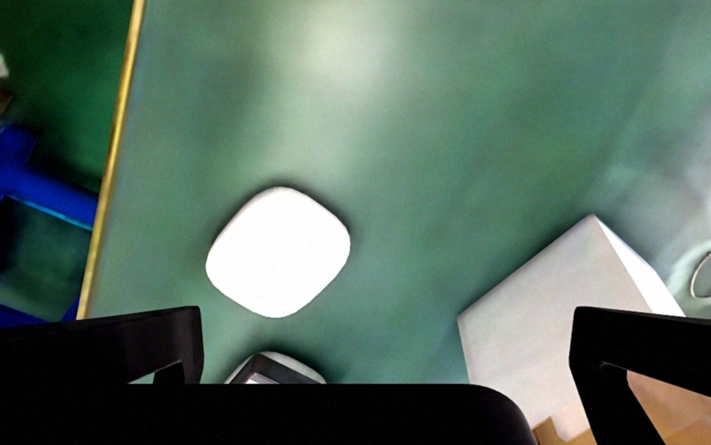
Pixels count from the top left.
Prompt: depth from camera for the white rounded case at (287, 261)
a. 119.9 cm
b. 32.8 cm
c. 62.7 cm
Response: b

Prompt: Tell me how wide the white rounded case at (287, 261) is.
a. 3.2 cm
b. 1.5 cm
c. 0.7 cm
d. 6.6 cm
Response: d

